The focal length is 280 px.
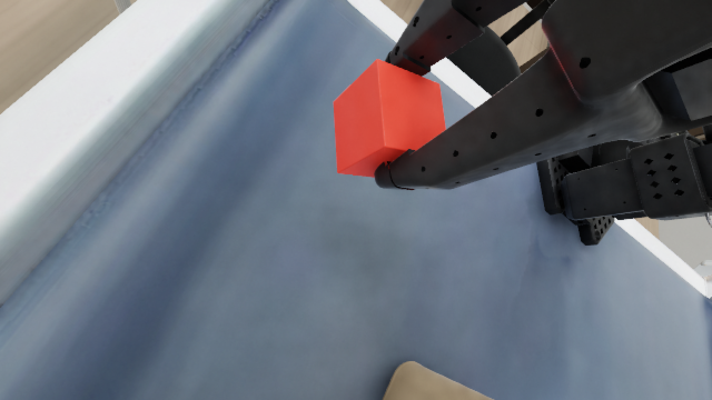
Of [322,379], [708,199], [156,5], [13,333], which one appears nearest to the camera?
[13,333]

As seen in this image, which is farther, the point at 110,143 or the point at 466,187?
the point at 466,187

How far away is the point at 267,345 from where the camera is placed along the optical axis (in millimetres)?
142

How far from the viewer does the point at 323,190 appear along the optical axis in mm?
173

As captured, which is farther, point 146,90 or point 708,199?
point 708,199

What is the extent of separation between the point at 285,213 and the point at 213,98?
72 mm

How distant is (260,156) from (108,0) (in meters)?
1.068

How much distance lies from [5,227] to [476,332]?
0.240 m

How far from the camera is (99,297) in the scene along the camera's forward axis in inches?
4.60

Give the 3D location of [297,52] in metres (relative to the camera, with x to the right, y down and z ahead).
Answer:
(-0.038, -0.096, 0.186)

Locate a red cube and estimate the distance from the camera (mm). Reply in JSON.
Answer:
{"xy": [376, 136], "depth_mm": 88}

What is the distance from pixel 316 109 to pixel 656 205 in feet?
0.768

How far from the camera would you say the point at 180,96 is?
13.9 centimetres

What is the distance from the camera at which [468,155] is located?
70 millimetres

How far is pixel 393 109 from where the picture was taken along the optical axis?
8.9 cm

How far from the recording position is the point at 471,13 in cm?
8.1

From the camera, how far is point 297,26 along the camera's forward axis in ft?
0.615

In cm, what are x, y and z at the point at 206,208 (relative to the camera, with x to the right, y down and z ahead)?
(-7.6, 0.4, 14.4)
